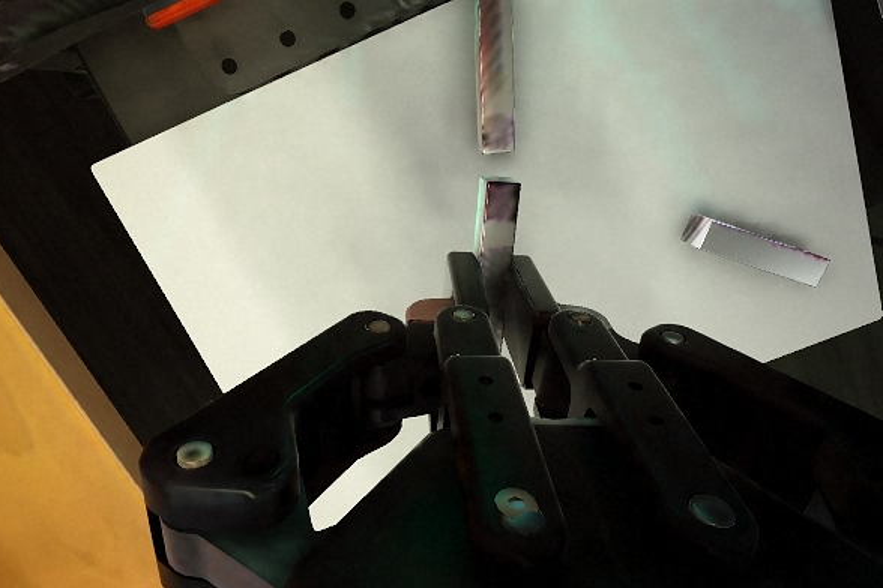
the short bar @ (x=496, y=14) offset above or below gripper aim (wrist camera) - up by 7 cm
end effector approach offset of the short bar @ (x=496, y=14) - 9 cm
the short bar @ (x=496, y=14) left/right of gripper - right
